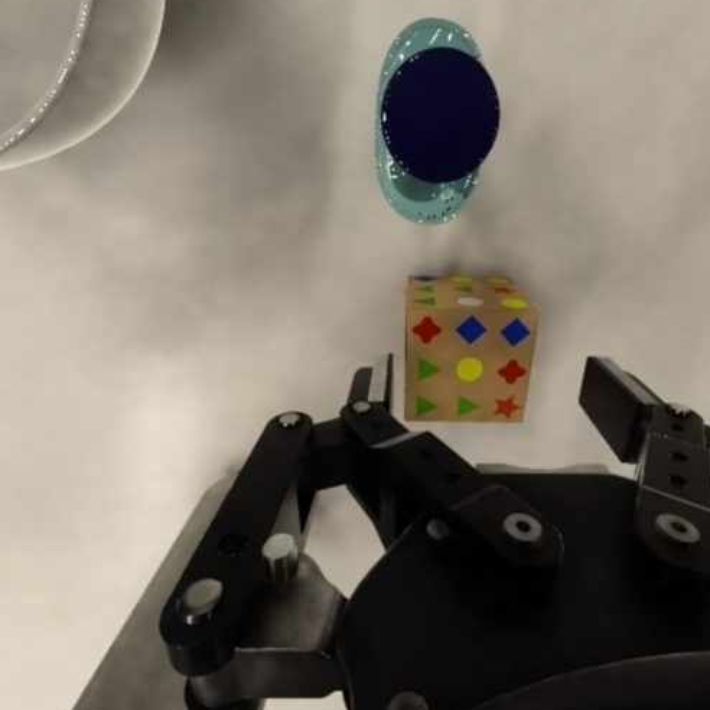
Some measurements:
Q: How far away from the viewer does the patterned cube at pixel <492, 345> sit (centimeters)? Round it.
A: From the lens, the patterned cube at pixel <492, 345> is about 16 cm away.
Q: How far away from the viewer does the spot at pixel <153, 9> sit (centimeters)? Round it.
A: From the lens, the spot at pixel <153, 9> is about 13 cm away.
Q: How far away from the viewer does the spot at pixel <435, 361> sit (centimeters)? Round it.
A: From the lens, the spot at pixel <435, 361> is about 17 cm away.
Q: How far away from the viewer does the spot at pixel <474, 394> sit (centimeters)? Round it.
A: From the lens, the spot at pixel <474, 394> is about 17 cm away.
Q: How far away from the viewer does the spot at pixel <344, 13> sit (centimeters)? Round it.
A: From the lens, the spot at pixel <344, 13> is about 17 cm away.
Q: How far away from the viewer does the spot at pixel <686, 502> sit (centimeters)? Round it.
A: From the lens, the spot at pixel <686, 502> is about 7 cm away.
